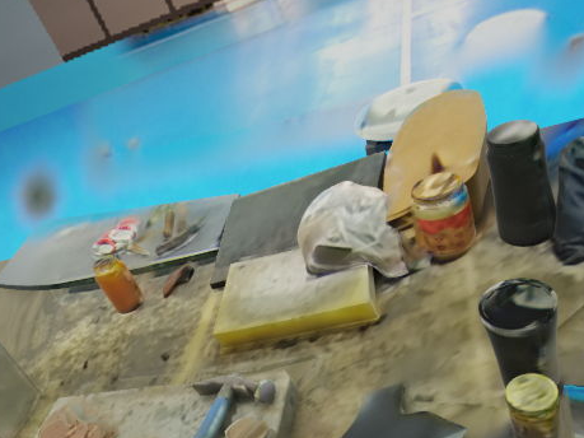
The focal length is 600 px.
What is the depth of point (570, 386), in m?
0.605
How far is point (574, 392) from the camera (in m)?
0.607
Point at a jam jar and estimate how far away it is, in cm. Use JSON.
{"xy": [456, 226], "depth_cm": 104.0}
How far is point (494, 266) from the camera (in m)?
1.010
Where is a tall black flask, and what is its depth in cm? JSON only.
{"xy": [529, 217], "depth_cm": 98.2}
